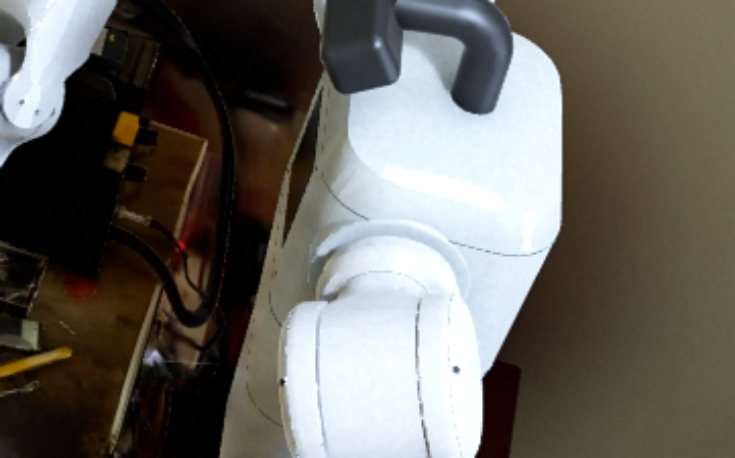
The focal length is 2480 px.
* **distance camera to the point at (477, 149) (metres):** 1.68
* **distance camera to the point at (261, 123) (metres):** 2.77
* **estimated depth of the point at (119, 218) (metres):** 2.40
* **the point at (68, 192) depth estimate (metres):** 2.26
